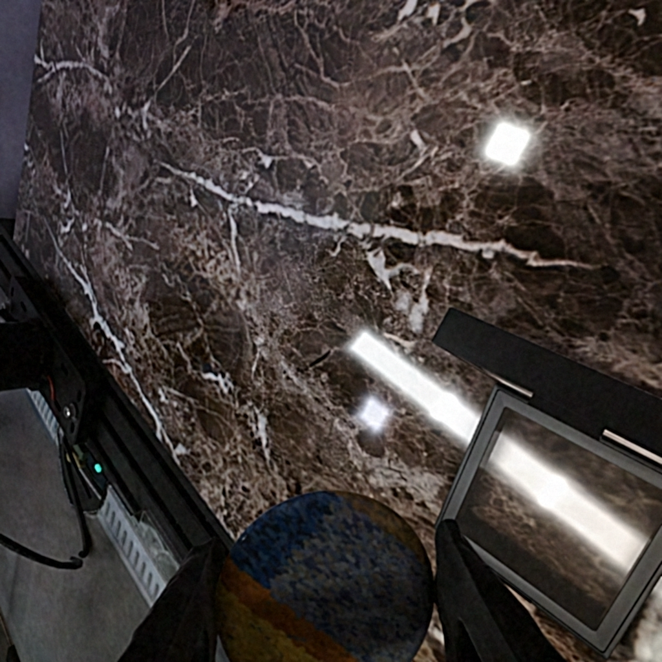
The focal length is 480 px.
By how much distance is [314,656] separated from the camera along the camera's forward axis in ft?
0.30

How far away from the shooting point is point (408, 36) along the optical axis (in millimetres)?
201

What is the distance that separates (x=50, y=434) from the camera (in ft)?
1.61

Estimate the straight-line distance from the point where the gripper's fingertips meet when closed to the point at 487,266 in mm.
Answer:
131

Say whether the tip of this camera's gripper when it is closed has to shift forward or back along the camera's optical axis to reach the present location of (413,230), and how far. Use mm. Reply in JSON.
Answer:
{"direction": "forward", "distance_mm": 110}

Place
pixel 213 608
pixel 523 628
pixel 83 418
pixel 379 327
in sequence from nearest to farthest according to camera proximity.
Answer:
pixel 523 628 → pixel 213 608 → pixel 379 327 → pixel 83 418

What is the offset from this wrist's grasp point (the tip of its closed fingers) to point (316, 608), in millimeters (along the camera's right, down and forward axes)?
(-2, 7, -4)

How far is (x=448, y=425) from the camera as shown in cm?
20.1

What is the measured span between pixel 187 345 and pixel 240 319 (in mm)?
61

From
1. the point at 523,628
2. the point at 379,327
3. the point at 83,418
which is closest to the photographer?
the point at 523,628

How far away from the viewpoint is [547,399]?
0.10m

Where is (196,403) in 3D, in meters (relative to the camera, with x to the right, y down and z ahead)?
(-0.091, 0.049, 0.322)

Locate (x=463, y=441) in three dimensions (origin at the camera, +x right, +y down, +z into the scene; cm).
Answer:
(5.5, 4.6, 19.7)

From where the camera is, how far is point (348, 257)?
0.753 feet

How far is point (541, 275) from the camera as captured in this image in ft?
0.57

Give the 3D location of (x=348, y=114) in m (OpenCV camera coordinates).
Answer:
(0.008, -0.102, 0.224)

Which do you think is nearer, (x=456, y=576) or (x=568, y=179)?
(x=456, y=576)

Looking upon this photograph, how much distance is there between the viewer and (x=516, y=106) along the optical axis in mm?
175

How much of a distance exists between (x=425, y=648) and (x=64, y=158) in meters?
0.47

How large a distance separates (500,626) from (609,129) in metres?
0.15

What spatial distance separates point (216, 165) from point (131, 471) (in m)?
0.25

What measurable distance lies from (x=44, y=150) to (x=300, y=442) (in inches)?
16.02

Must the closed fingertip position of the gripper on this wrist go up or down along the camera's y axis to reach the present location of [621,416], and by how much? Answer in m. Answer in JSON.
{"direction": "up", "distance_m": 0.030}

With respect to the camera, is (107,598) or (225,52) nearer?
(225,52)

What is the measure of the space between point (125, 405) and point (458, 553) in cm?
35.6

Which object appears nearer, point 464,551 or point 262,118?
point 464,551

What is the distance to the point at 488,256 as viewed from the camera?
185mm
